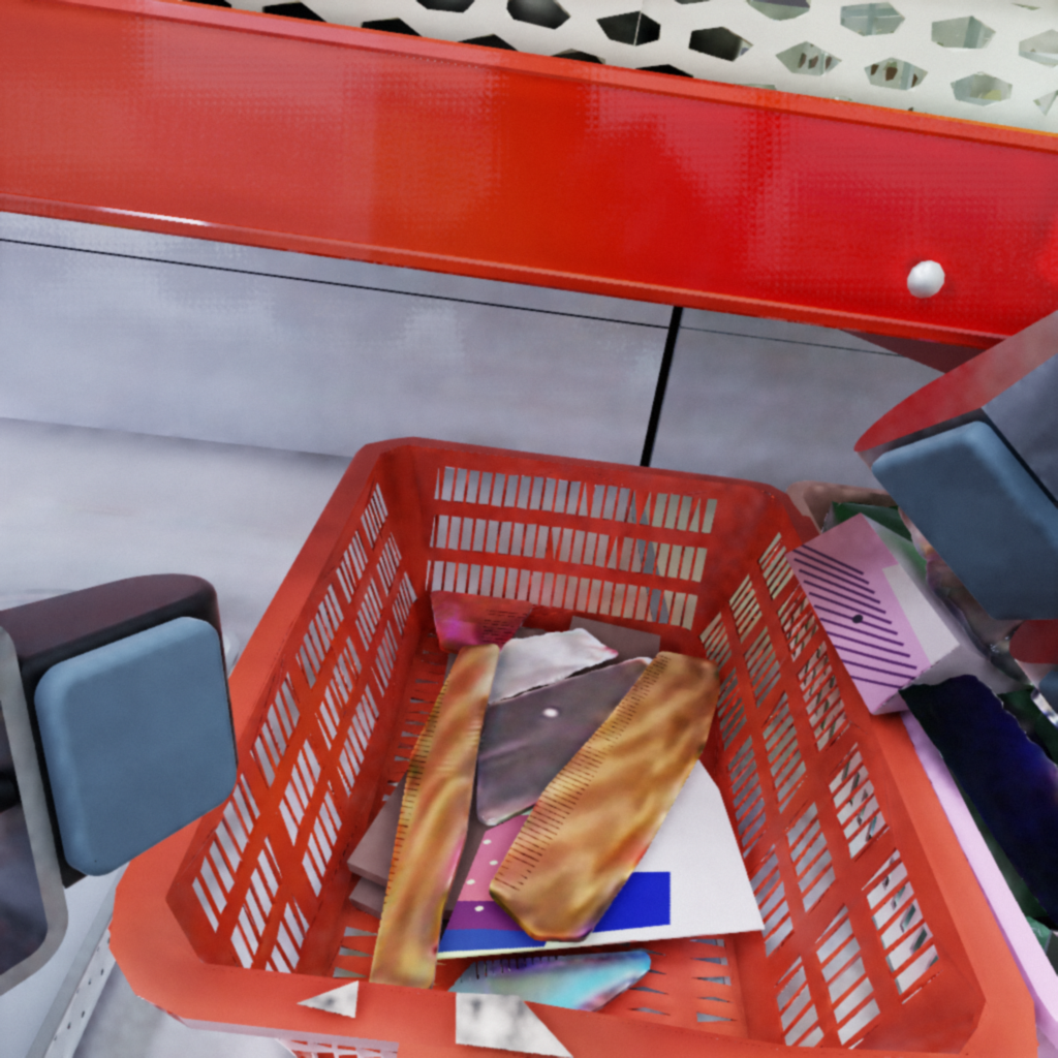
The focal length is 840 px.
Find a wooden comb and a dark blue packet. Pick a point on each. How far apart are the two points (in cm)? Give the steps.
Wooden comb: at (413, 954), depth ~ 34.0 cm
Dark blue packet: at (970, 723), depth ~ 33.8 cm
Difference in the image plane ~ 24.4 cm
Depth difference = 34.0 - 33.8 = 0.2 cm
Total distance = sqrt(difference in the image plane**2 + depth difference**2) = sqrt(24.4**2 + 0.2**2) = 24.4 cm
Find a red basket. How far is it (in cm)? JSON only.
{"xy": [149, 945], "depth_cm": 24.4}
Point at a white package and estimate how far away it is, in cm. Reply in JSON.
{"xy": [652, 906], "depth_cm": 37.6}
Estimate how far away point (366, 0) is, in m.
0.189
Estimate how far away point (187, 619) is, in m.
0.087
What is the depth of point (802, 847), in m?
0.455
